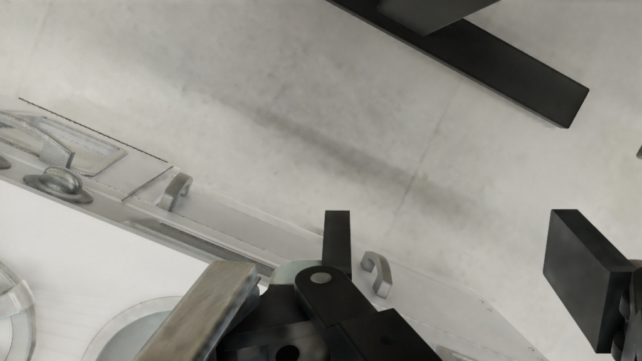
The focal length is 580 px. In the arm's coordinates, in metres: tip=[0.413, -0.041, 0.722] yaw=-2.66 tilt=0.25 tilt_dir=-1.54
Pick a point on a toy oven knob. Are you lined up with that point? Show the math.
Toy oven knob: pixel (59, 177)
Where the gripper would land: (308, 127)
Gap right in the image ≈ -0.233 m
Gap up in the image ≈ -0.024 m
Image right, in the arm's axes = (cos(yaw), sin(yaw)) = (cos(-2.66), sin(-2.66)) = (-0.886, -0.463)
Image up, in the arm's axes = (-sin(yaw), cos(yaw)) = (0.463, -0.886)
Move = gap right × image right + gap up × image up = -0.233 × (-0.886, -0.463) + (-0.024) × (0.463, -0.886) = (0.195, 0.129) m
Target = tip + move = (0.413, -0.041) + (0.195, 0.129) = (0.608, 0.088) m
Distance to move = √(0.195² + 0.129²) = 0.234 m
Lined up (within 0.02 m)? 0.234 ≥ 0.02, so no
